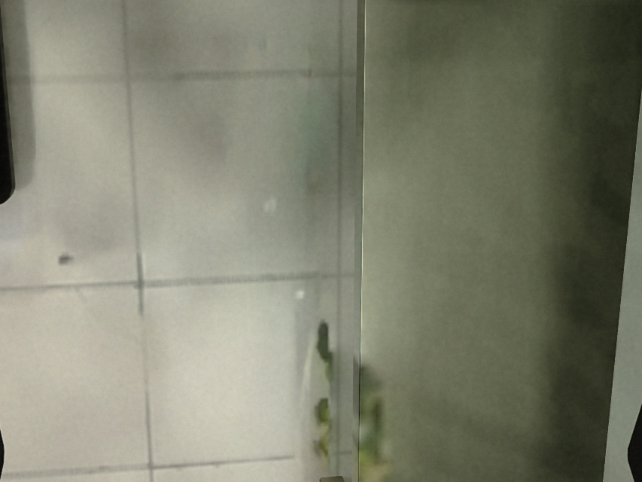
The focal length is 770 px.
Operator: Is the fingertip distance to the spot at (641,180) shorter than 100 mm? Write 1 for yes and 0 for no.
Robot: 0
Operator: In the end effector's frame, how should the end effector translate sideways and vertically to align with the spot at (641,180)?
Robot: right by 134 mm / down by 46 mm
